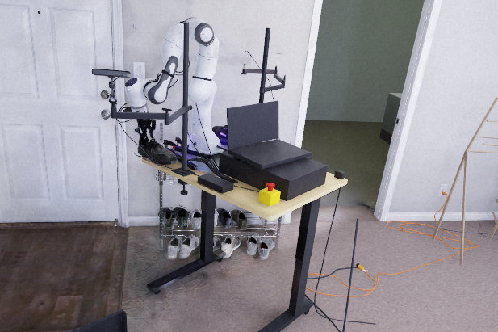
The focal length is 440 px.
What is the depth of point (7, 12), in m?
2.813
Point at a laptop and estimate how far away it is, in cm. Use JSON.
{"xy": [280, 152], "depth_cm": 227.6}
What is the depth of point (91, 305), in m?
2.710
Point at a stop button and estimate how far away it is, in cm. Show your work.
Pixel: (268, 193)
Endpoints: (268, 205), (271, 182)
Size in the image = √((271 − 268)² + (205 − 182)²) = 23 px
True size ≈ 10.8 cm
Distance from the camera = focal length × true size / size in the image = 440 × 10.8 / 23 = 206.6 cm
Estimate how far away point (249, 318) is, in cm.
270.7
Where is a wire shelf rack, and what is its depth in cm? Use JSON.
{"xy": [161, 182], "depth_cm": 304.9}
